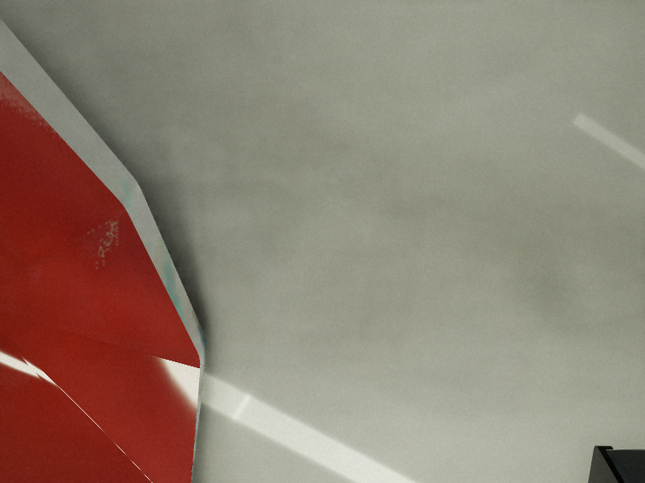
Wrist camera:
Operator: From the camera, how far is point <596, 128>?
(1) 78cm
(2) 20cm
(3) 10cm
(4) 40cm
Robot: 3
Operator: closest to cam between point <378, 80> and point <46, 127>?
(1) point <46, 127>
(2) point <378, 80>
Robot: 1
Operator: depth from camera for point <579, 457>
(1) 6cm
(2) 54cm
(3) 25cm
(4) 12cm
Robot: 4
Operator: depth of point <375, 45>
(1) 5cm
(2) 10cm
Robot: 2
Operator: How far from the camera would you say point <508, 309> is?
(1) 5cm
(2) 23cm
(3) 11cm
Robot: 3
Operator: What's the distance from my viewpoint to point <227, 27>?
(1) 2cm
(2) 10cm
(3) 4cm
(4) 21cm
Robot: 2
